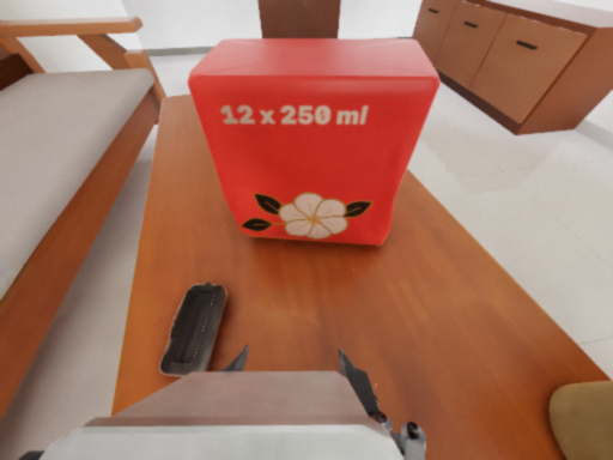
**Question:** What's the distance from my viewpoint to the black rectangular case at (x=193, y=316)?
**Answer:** about 29.5 centimeters

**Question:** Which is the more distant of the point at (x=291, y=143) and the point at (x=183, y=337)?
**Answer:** the point at (x=183, y=337)

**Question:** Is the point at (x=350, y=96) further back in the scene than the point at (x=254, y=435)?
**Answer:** yes

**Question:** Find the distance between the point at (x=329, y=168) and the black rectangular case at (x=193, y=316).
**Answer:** about 25.8 centimeters

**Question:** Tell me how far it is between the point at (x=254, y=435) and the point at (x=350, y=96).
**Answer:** about 23.3 centimeters

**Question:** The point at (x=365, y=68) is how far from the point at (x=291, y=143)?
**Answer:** about 9.5 centimeters

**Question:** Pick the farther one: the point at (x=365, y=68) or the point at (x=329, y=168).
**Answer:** the point at (x=329, y=168)

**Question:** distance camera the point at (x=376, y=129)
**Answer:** about 22.7 centimeters

